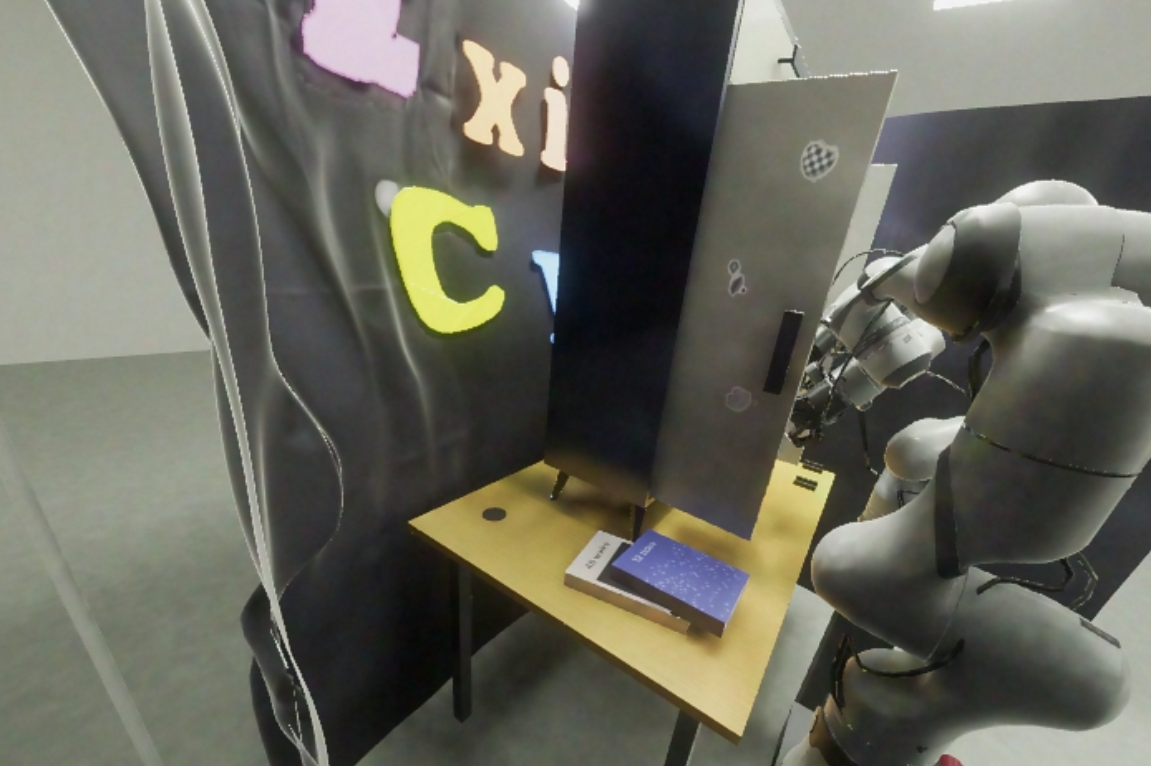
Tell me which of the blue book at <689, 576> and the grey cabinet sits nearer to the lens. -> the grey cabinet
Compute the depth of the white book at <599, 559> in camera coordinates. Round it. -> roughly 93 centimeters
